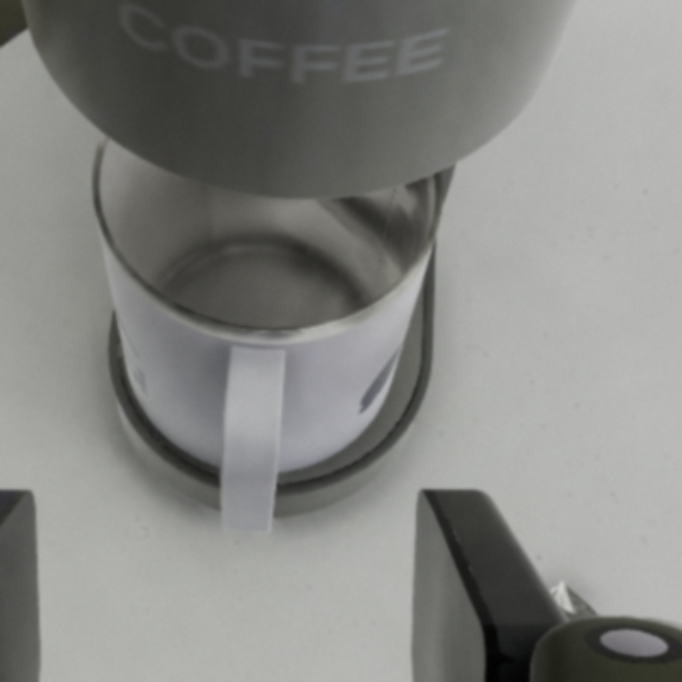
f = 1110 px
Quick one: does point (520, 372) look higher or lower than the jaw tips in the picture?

Higher.

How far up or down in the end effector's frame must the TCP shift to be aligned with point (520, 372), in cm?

Down: 3.0 cm.

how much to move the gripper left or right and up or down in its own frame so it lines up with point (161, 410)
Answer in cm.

Left: 2.6 cm, down: 2.8 cm.

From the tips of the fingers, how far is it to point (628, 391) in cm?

30.9 cm.

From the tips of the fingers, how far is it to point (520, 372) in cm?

29.7 cm.

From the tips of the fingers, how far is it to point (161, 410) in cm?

21.3 cm.

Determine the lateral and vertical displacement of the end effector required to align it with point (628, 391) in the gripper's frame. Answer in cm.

Right: 13.4 cm, down: 3.6 cm.

